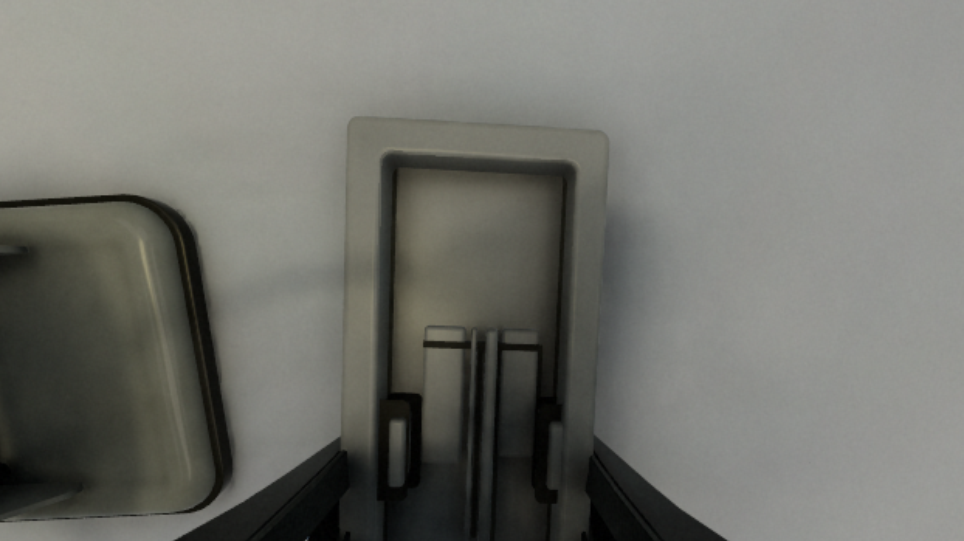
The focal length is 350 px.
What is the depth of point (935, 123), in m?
0.11
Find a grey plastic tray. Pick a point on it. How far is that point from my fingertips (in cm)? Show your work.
Where the fingertips would meet: at (469, 452), depth ≈ 9.4 cm
Grey plastic tray: at (437, 237), depth ≈ 8.6 cm
Ahead = object depth − fingertip depth = 8.6 − 9.4 = -0.8 cm
Right of the fingertips ≈ -0.7 cm
Down from the fingertips ≈ -5.6 cm
Distance = √(ahead² + right² + down²) = √((-0.8)² + (-0.7)² + (-5.6)²) = 5.7 cm
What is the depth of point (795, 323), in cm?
11.4
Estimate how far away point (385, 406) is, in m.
0.08
